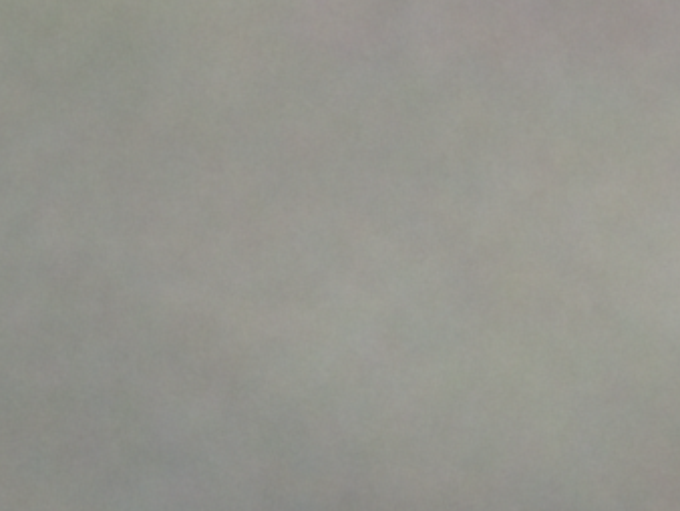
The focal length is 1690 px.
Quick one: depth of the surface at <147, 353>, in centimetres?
25.1 centimetres
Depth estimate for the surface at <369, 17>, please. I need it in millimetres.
263 millimetres
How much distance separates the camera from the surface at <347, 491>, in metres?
0.260 metres
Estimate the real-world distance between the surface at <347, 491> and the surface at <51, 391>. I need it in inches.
1.9 inches
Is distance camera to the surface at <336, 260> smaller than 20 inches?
yes
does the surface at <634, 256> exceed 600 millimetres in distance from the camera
no
